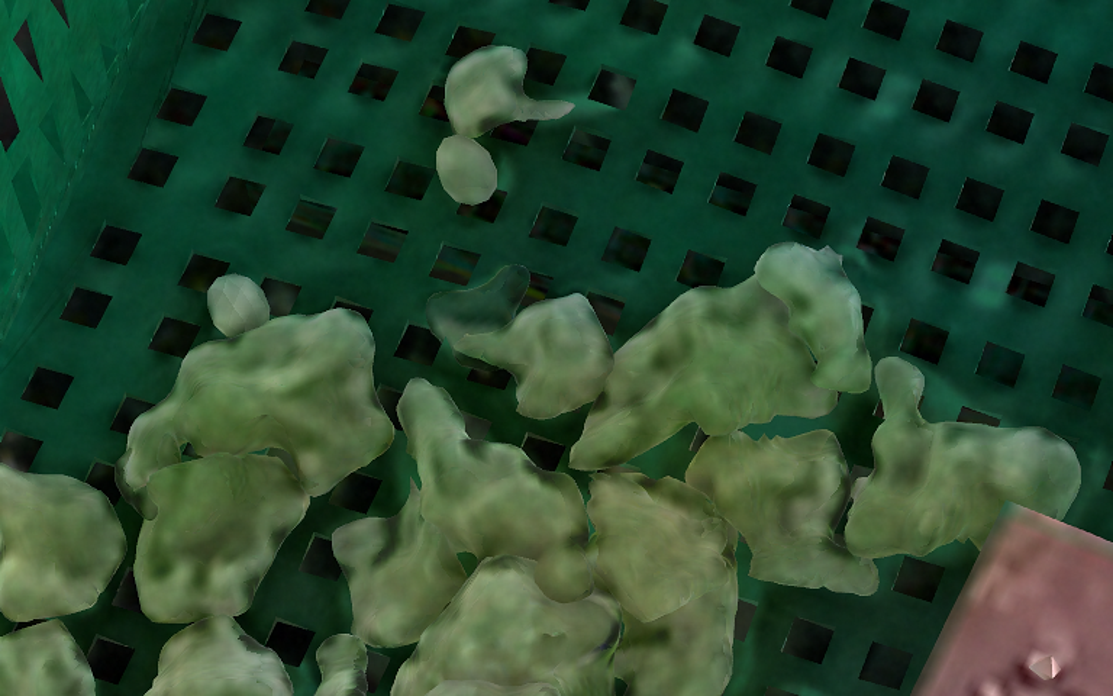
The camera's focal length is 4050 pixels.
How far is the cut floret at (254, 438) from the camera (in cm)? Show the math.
True size ≈ 8.4 cm
Endpoints: (134, 576), (362, 315)
Size in the image = √((362 - 134)² + (576 - 315)²) = 347 px
Depth = focal length · true size / size in the image = 4050 · 8.4 / 347 = 98.0 cm
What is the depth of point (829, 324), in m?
0.982
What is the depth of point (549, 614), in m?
0.927
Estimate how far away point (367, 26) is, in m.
1.058
